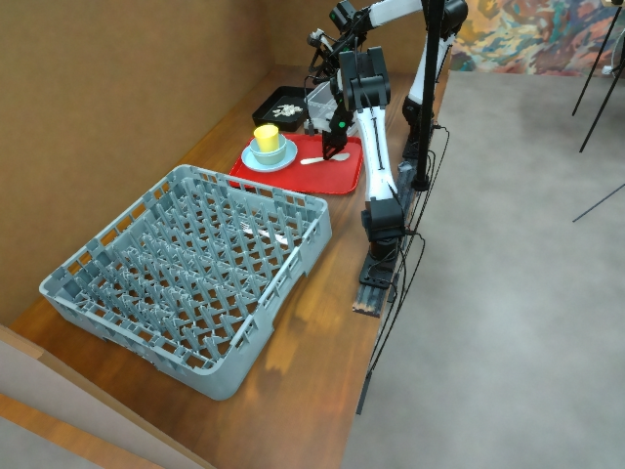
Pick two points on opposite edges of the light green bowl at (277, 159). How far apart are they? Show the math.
Actual size ≈ 10.0 cm
Edge pixels: (255, 159), (285, 151)
Apparent size = √((285 − 255)² + (159 − 151)²) = 31 px
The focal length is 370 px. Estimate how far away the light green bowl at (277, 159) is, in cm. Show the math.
Depth = focal length × actual size / apparent size = 370 × 10.0 / 31 = 119.4 cm
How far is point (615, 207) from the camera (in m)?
1.989
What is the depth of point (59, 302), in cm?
78.8
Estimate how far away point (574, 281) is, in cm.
169.9
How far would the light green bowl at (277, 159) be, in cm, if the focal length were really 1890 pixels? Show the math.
Depth = focal length × actual size / apparent size = 1890 × 10.0 / 31 = 609.7 cm
